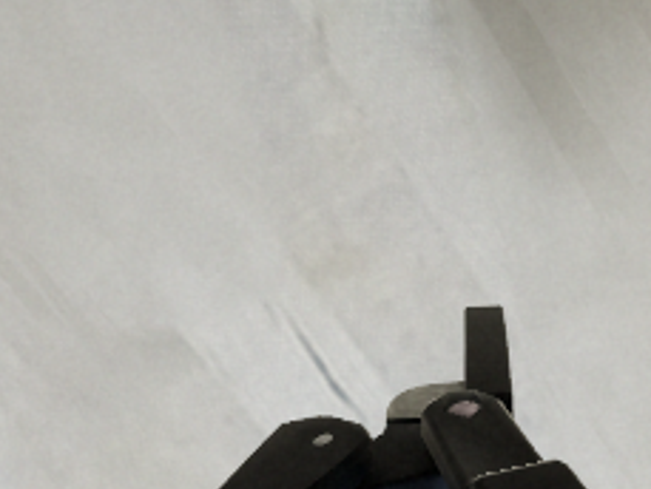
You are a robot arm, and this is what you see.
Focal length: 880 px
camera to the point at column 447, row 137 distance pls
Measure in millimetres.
200 millimetres
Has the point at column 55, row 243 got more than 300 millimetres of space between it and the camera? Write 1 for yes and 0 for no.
0
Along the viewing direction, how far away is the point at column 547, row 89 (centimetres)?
19.3 centimetres
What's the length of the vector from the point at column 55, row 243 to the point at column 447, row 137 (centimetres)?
9.3 centimetres
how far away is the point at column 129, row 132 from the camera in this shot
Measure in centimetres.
20.9 centimetres
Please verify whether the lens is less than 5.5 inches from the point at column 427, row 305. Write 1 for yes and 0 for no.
0
